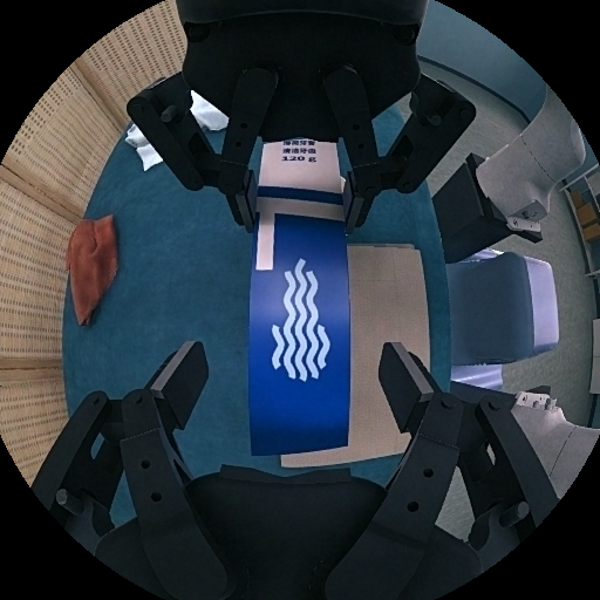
[INFO] depth reading for the spot at pixel column 326, row 399: 111 millimeters
[INFO] the toothpaste box located at column 318, row 339–the spot at pixel column 326, row 399 distance: 32 millimeters
[INFO] measured depth of the spot at pixel column 367, row 266: 292 millimeters
[INFO] the spot at pixel column 386, row 362 → the reddish-brown cloth located at column 88, row 254 length: 419 millimeters
[INFO] farther from camera (the toothpaste box located at column 318, row 339 vs the reddish-brown cloth located at column 88, row 254): The reddish-brown cloth
[INFO] depth of the spot at pixel column 445, row 298: 290 millimeters
[INFO] the spot at pixel column 186, row 307-the spot at pixel column 386, row 362 closer to camera: The spot at pixel column 386, row 362
[INFO] depth at the spot at pixel column 311, row 273: 121 millimeters
